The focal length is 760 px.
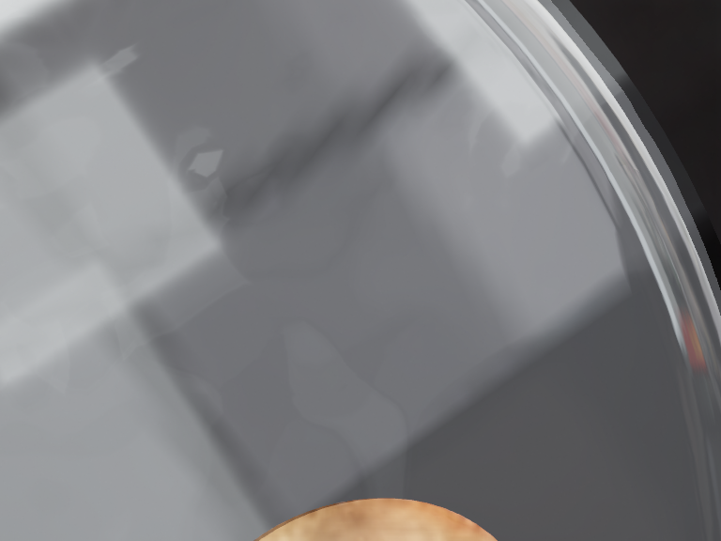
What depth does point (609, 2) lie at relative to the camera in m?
0.17

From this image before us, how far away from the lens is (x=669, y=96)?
0.558ft

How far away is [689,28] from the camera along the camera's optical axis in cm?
16.4

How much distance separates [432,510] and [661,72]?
10.8 cm

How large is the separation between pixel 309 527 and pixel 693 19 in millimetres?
133

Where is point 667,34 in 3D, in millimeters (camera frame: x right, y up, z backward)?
(68, 52, -168)

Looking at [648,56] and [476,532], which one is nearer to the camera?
[476,532]

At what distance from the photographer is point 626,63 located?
176mm

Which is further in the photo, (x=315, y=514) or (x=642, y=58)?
(x=642, y=58)

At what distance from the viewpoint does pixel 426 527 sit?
0.15 metres

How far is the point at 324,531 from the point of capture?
147 mm

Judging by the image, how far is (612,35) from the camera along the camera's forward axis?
17.6 cm

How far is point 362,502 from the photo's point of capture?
151 mm

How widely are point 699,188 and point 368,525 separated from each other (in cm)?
10.2

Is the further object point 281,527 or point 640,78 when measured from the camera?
point 640,78

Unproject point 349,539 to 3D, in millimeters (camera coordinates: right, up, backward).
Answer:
(-2, -51, -145)

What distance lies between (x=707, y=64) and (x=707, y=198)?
2.9cm

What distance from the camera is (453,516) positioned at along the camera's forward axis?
0.15 metres

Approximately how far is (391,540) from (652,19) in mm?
125

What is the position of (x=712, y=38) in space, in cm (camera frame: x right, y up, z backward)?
(7.4, 4.9, -16.2)
